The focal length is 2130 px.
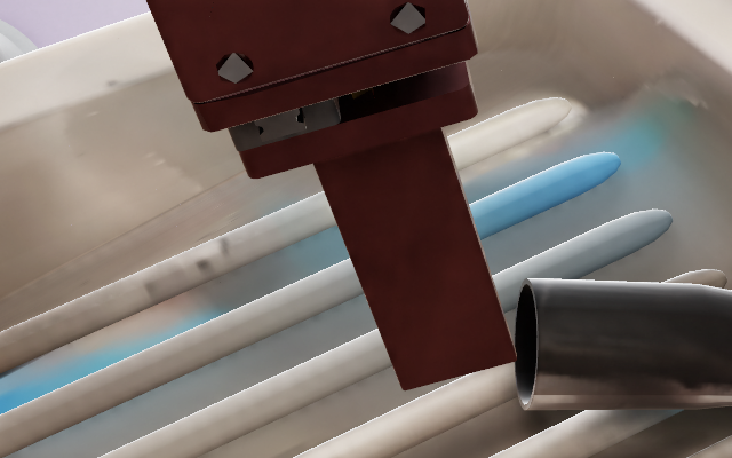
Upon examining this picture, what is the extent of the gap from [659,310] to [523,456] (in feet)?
0.174

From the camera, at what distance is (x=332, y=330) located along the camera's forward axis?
0.591 metres

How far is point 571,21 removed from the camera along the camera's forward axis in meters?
0.655

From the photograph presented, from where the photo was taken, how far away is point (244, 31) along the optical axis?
0.309 meters

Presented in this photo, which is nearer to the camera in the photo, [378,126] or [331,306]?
[378,126]

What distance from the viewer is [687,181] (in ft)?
2.022

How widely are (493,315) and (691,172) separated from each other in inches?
9.61

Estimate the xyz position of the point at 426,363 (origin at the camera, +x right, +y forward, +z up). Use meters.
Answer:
(0.011, 0.392, -0.025)

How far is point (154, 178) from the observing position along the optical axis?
2.046 ft

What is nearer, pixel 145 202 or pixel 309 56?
pixel 309 56

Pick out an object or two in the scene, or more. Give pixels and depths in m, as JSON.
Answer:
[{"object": "dark tube", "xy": [617, 358], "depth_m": 0.539}]

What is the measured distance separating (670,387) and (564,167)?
98mm

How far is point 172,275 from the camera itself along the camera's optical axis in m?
0.600

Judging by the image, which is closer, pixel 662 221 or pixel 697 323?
pixel 697 323

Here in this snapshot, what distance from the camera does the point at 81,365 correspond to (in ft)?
1.925

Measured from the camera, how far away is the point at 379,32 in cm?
31.2

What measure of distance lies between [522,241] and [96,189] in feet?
0.408

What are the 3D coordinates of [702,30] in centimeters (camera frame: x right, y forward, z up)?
(9.9, 62.5, 5.8)
